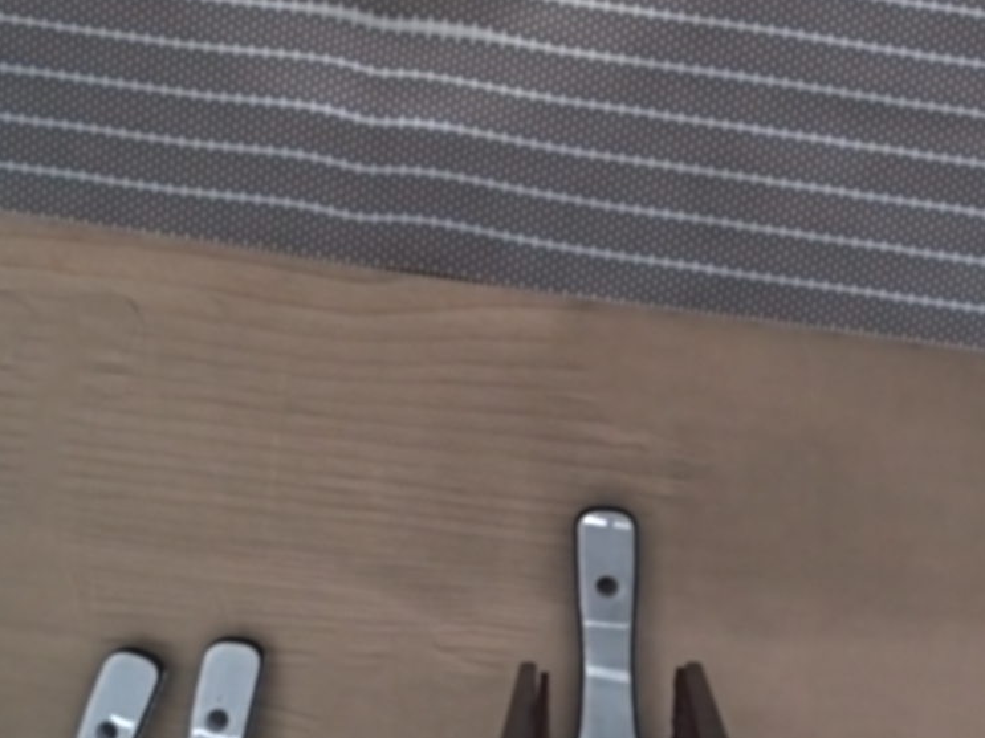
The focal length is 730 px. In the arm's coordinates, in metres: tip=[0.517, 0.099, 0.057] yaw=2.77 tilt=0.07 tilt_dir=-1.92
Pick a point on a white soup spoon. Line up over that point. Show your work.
White soup spoon: at (601, 555)
Going straight down, the gripper lands at: (607, 657)
Error right in the image: about -0.002 m
Error up in the image: about 0.026 m
Image right, in the arm's axes = (cos(yaw), sin(yaw)) = (cos(2.77), sin(2.77)) = (-0.932, 0.363)
Image up, in the arm's axes = (-sin(yaw), cos(yaw)) = (-0.363, -0.932)
Move = error right * image right + error up * image up = -0.002 * (-0.932, 0.363) + 0.026 * (-0.363, -0.932) = (-0.008, -0.025) m
Goal = tip + move = (0.517, 0.099) + (-0.008, -0.025) = (0.509, 0.074) m
Length of the move = sqrt((-0.008)^2 + (-0.025)^2) = 0.026 m
Already lined up (within 0.02 m)? 0.026 >= 0.02, so no
